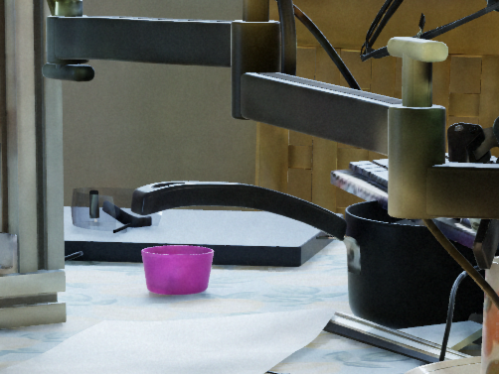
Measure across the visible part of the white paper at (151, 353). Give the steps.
Actual span ≈ 20.5 cm
Endpoints: (23, 361), (306, 345)
Span in pixels = √((306 - 23)² + (361 - 345)²) = 283 px
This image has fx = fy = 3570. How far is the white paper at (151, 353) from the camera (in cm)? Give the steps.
Distance = focal length · actual span / span in pixels = 3570 · 20.5 / 283 = 258.6 cm
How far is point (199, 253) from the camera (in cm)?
286.1
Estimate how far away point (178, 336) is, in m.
2.607
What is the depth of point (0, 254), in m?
2.662
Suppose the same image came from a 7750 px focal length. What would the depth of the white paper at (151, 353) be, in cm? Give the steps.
Distance = focal length · actual span / span in pixels = 7750 · 20.5 / 283 = 561.4 cm
